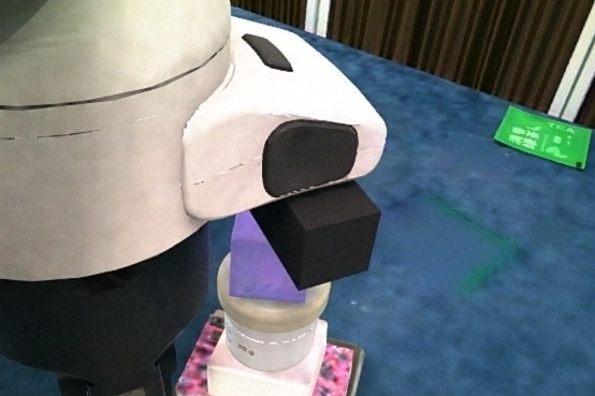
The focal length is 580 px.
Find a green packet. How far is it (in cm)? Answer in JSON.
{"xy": [517, 125], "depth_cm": 66.0}
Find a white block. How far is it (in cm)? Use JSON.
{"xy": [295, 390], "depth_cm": 29.5}
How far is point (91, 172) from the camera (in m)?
0.119
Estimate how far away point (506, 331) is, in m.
0.430
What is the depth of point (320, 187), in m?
0.172
